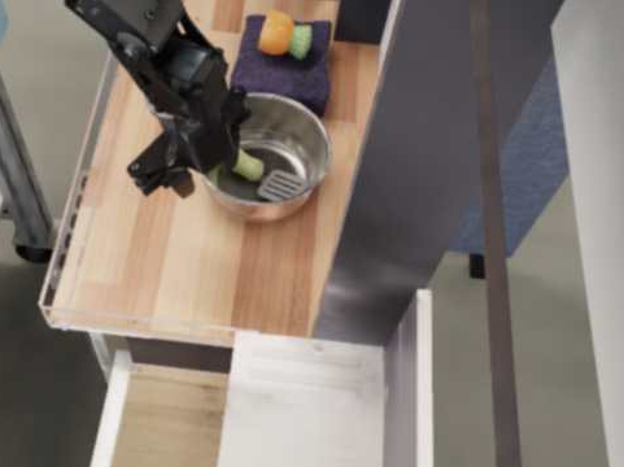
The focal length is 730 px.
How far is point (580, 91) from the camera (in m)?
0.24
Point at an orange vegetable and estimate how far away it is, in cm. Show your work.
Pixel: (273, 38)
Edges: (262, 29), (309, 42)
Size in the image = √((309 - 262)² + (42 - 29)²) = 49 px
Actual size ≈ 4.5 cm
Distance from the camera = focal length × actual size / size in the image = 730 × 4.5 / 49 = 67.0 cm
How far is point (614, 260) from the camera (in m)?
0.20
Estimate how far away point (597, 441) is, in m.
1.07
